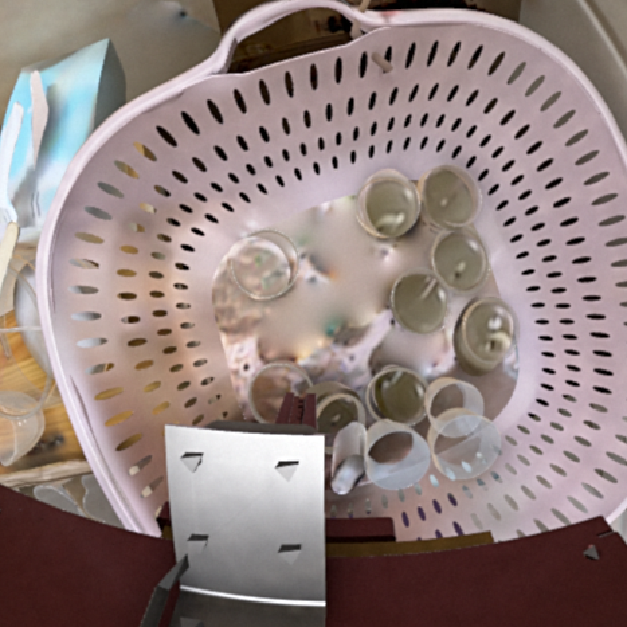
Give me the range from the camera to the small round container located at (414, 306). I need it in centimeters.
24
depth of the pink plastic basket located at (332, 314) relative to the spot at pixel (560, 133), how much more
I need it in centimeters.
9
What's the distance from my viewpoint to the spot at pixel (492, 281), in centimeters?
26
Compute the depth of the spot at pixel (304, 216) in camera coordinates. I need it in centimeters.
25
